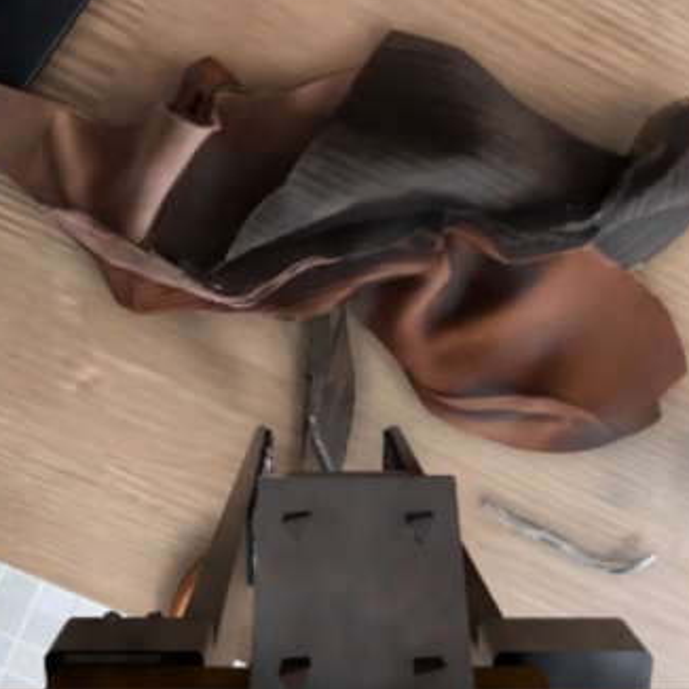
How far is the brown cloth rags near (x=518, y=182) located from the thin grey strip near (x=516, y=525)?
(A) 151 mm (B) 275 mm

A

How far is the point at (x=497, y=356) located from the point at (x=537, y=442)?
(A) 23 mm (B) 47 mm

B

How far is the point at (x=155, y=176) located from the point at (x=235, y=241)?
(A) 24 mm (B) 35 mm

B

How far is the point at (x=394, y=159) located from the point at (x=529, y=425)?
(A) 571 mm (B) 271 mm (C) 129 mm (D) 1203 mm

C

Work out how far the brown cloth rags near (x=518, y=182) is from the camera's viewpoint.
(A) 88 mm (B) 138 mm

B

Which one is deeper in the image, the point at (x=146, y=645) or the thin grey strip near (x=516, y=525)?
(A) the point at (x=146, y=645) (B) the thin grey strip near (x=516, y=525)

B

What is the depth value of the point at (x=529, y=425)?
(A) 191 mm (B) 101 mm

A

